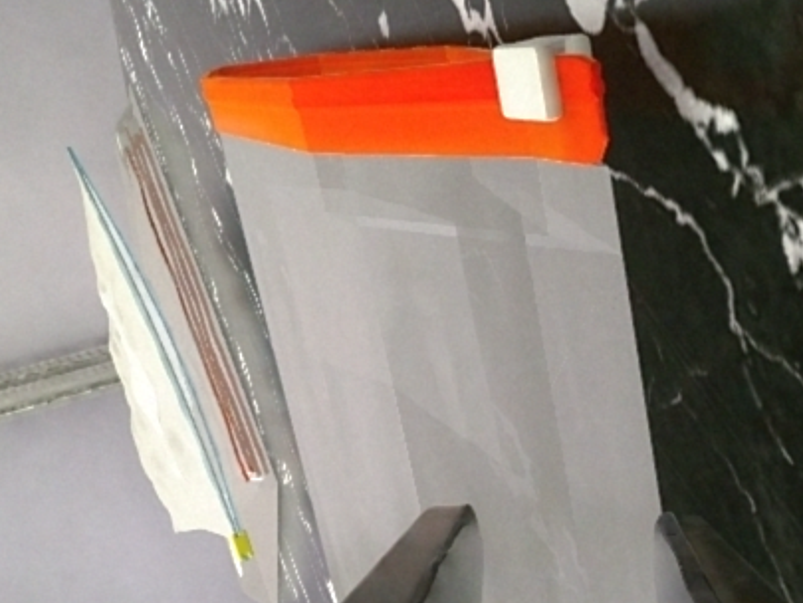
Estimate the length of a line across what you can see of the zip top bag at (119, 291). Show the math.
Real size ≈ 25.4 cm
Endpoints: (66, 147), (206, 529)
Size in the image = √((206 − 66)² + (529 − 147)²) = 407 px
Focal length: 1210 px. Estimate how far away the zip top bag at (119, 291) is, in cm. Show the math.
Depth = focal length × real size ÷ size in the image = 1210 × 25.4 ÷ 407 = 75.5 cm
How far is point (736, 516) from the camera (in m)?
0.186
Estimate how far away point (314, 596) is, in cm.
64.9
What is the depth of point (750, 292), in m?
0.164
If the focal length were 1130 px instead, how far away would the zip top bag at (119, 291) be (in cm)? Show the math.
Depth = focal length × real size ÷ size in the image = 1130 × 25.4 ÷ 407 = 70.5 cm
